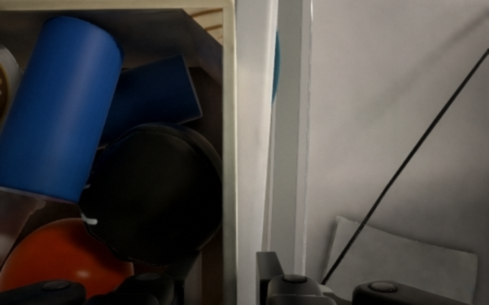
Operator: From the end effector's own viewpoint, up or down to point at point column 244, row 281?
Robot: Down
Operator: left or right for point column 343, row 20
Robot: Right
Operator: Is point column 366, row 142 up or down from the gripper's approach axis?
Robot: Up
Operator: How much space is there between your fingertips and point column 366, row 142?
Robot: 21.5 centimeters
